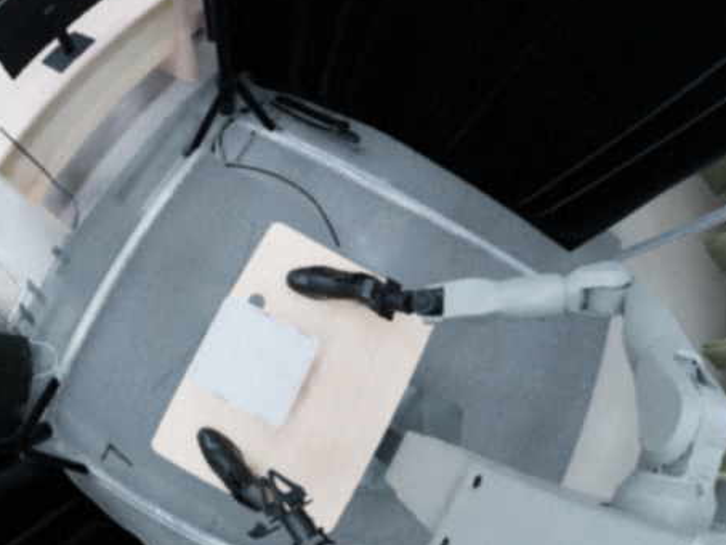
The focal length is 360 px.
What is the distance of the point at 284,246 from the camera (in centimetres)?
106.1

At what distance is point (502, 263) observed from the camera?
2062 mm

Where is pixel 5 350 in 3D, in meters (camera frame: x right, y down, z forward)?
(-1.732, 0.407, 1.092)

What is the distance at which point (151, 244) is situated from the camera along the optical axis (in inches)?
63.64

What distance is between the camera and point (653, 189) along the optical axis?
4.411 ft

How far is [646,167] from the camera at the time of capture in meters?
1.279

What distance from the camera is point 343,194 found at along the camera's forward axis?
1.922 m

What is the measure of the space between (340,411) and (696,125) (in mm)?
1785

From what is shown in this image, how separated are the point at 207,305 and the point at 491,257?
160.1cm

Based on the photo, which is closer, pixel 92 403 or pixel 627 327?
pixel 627 327

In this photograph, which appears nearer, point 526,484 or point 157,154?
point 526,484

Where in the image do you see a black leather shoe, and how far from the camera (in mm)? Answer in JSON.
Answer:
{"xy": [229, 462], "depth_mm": 816}

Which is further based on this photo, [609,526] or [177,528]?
[177,528]

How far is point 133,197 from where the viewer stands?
164.0 cm

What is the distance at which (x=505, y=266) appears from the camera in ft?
6.767

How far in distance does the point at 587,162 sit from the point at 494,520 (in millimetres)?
1699

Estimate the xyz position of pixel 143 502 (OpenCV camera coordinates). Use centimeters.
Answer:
(-106.0, 114.5, 127.1)

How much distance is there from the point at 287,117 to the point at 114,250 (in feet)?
4.086
